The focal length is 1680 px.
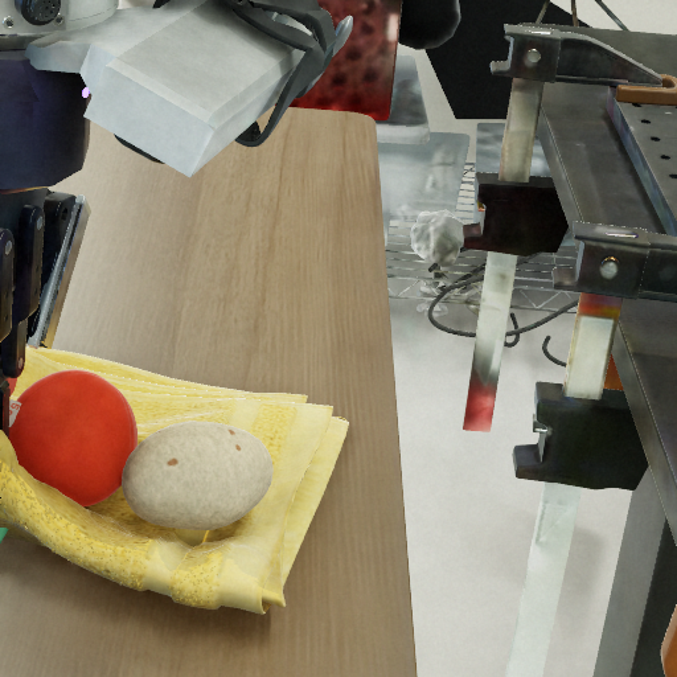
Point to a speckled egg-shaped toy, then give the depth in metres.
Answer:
(160, 476), 0.628 metres

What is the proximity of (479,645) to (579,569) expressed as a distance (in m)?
0.193

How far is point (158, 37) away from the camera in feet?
1.685

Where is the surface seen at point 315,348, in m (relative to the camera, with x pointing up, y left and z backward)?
(-0.005, 0.011, -0.830)

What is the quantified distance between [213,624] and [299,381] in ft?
0.614

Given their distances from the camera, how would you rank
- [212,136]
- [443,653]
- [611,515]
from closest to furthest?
1. [212,136]
2. [443,653]
3. [611,515]

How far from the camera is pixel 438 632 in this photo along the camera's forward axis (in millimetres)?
1767

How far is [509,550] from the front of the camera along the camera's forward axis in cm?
190.7

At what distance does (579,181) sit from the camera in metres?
0.874

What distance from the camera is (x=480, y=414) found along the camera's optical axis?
1.060m

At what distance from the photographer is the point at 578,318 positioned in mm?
731

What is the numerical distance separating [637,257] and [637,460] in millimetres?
100

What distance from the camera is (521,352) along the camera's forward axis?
7.615 ft

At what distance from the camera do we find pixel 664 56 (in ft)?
3.503

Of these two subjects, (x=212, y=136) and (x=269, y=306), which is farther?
(x=269, y=306)

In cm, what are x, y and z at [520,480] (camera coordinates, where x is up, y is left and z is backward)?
(-17.2, -22.1, -203.7)

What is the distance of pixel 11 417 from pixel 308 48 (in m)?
0.192

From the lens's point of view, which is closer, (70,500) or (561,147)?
(70,500)
